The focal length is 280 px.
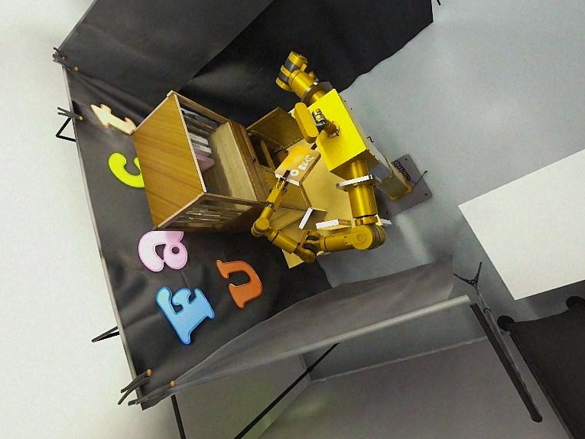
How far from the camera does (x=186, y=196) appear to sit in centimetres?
122.9

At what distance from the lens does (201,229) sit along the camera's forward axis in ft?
5.031

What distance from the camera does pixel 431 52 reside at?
2.433 meters

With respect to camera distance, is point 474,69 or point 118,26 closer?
point 118,26

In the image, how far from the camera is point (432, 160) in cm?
240.0

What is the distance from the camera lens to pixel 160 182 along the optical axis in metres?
1.320

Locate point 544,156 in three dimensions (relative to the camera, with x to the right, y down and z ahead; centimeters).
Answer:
(185.4, -46.4, 203.5)

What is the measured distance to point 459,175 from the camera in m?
2.295

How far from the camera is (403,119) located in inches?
99.63

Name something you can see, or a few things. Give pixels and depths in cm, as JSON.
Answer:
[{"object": "wooden cabinet", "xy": [180, 180], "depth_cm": 125.4}]

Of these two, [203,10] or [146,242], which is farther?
[203,10]

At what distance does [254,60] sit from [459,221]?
81.07 inches

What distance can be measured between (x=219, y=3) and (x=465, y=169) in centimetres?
214.3

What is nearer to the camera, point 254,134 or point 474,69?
point 254,134

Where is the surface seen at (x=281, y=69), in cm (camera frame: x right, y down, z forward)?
(-5.2, -73.6, 134.2)

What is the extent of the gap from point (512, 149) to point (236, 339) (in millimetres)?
2376

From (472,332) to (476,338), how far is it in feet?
0.151

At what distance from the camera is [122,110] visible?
69.86 inches
